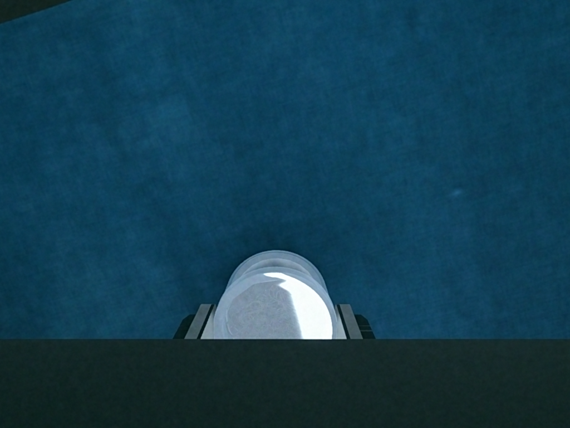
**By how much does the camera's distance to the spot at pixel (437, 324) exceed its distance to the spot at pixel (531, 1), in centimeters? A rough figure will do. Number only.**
4

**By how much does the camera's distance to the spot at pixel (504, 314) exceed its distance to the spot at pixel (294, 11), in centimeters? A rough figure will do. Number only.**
4

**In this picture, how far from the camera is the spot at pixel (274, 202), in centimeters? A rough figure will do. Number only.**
21

